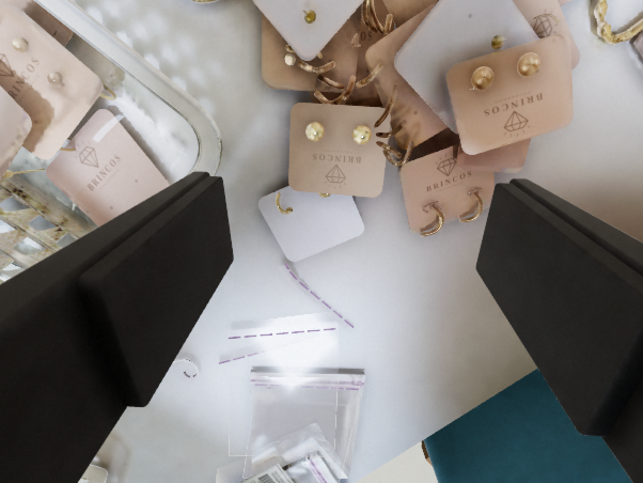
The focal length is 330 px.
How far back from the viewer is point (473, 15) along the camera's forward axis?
0.127 m

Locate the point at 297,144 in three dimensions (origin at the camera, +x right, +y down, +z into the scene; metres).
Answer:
(-0.012, -0.051, 0.166)

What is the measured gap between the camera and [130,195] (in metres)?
0.177

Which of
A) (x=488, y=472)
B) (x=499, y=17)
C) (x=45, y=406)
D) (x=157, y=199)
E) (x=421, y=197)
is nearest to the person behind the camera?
(x=45, y=406)

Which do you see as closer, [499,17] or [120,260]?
[120,260]

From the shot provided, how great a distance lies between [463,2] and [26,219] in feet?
0.751

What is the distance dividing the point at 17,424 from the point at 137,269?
1.9 cm

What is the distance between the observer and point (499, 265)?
0.067m

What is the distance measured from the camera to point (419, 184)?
0.169m

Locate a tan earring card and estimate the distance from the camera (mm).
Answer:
[341,154], 165 mm

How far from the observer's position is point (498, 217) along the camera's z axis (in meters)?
0.068

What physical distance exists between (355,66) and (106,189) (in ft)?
0.481

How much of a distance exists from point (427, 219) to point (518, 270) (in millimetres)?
125

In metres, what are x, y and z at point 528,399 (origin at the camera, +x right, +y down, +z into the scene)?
(0.175, 0.132, 0.282)

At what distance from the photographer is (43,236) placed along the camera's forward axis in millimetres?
169

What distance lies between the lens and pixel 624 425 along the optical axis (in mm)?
41

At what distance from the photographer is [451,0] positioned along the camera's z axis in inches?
4.92

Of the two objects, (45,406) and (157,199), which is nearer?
(45,406)

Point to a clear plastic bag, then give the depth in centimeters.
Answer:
(266, 373), 21.5 centimeters
